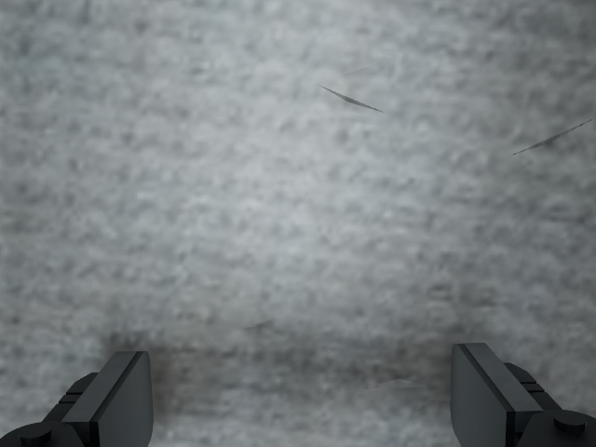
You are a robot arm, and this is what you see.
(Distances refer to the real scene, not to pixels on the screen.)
distance between the point at <539, 395> and the point at <107, 441>:
8 centimetres.
the point at <107, 441> depth from viewpoint:
11 centimetres.
the point at <561, 432> vs the point at <475, 359> farther:
The point at <475, 359>.
depth to the point at <507, 403>:
11 centimetres.
camera depth of the point at <492, 425>:
12 centimetres.
